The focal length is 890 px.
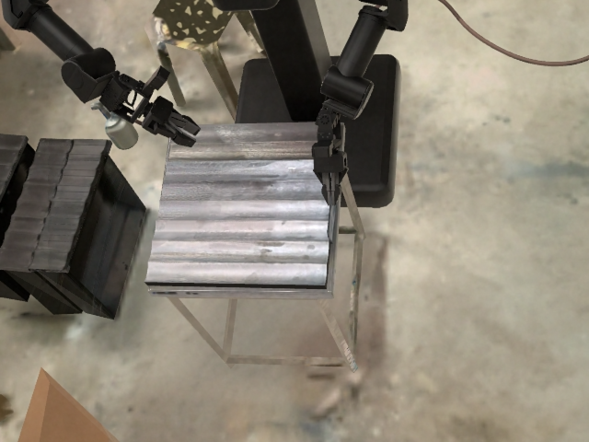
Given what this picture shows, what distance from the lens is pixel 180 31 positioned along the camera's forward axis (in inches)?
123.19

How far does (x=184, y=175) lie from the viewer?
8.164 ft

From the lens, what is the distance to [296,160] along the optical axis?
95.57 inches

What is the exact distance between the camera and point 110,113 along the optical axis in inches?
133.63

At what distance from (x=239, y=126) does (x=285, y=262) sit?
45.3cm

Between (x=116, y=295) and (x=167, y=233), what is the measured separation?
0.848m

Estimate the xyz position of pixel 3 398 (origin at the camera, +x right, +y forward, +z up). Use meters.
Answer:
(-1.007, 3.089, -0.612)

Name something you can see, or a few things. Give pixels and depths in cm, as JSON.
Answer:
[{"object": "beige frame stand", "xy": [225, 352], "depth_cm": 293.4}, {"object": "black box", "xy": [80, 216], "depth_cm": 286.9}, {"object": "black cabinet", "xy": [39, 187], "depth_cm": 296.7}]

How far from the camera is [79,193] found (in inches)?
115.02

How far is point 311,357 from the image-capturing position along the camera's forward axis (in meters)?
2.876

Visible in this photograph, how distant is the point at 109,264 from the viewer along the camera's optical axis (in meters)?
3.243

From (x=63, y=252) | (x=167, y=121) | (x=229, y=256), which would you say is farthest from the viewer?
(x=63, y=252)

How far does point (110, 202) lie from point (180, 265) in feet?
3.384

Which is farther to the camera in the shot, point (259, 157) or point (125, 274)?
point (125, 274)

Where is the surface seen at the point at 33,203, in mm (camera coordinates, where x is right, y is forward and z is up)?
(-859, 2941, 56)

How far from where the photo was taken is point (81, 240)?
3108 mm

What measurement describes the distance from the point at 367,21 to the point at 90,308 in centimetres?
147.6

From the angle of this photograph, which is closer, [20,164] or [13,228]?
[13,228]
